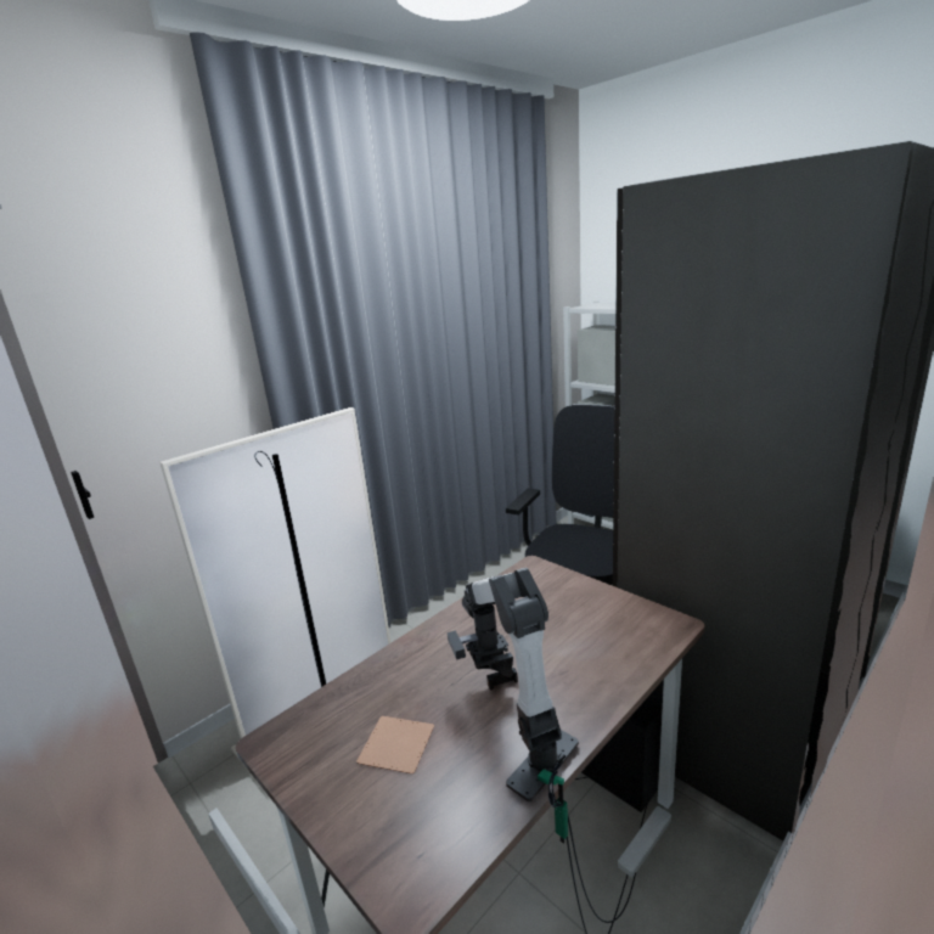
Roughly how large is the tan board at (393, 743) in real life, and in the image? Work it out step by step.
True span: about 14.8 cm
Opposite edges: (368, 738), (424, 749)
Apparent span = sqrt((424 - 368)^2 + (749 - 738)^2) = 57 px
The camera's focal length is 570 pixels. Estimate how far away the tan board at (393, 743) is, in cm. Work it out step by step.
Distance from the camera = focal length * true span / apparent span = 570 * 14.8 / 57 = 148.0 cm
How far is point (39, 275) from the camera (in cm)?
176.6
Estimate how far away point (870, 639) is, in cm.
230.2
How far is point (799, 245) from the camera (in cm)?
128.9
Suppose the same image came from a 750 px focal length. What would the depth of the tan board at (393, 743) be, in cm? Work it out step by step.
Distance from the camera = focal length * true span / apparent span = 750 * 14.8 / 57 = 194.7 cm
